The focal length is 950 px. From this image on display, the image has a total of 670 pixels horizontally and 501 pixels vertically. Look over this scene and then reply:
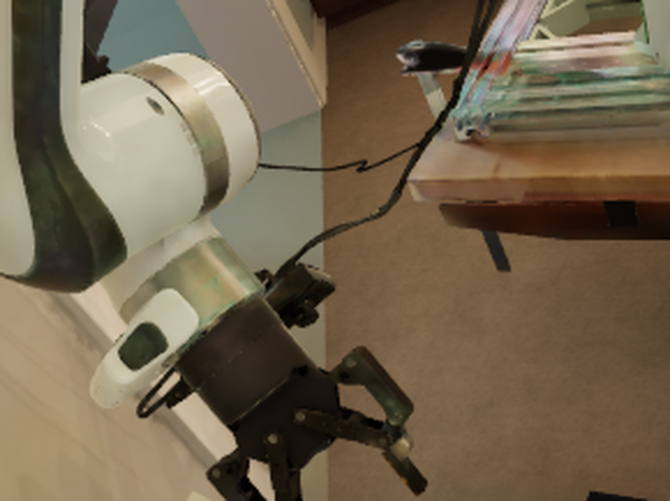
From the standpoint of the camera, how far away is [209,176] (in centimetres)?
56.6

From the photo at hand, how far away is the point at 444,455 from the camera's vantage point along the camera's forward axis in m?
1.854

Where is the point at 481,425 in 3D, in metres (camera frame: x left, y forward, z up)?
(-0.297, 1.872, -0.355)

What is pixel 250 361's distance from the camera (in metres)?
0.618

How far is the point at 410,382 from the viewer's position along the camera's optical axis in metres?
2.053

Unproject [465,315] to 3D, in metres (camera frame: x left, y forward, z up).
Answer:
(-0.298, 2.139, -0.148)

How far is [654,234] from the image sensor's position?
88.9 centimetres

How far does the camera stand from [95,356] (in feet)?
4.015

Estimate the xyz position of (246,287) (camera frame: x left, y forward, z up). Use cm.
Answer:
(5.8, 63.3, -2.5)

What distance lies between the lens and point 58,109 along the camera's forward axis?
0.481 metres

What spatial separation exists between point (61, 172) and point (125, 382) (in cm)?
15.4

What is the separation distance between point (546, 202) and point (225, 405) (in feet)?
1.435

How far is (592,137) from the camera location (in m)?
0.905

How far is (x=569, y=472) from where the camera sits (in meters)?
1.696
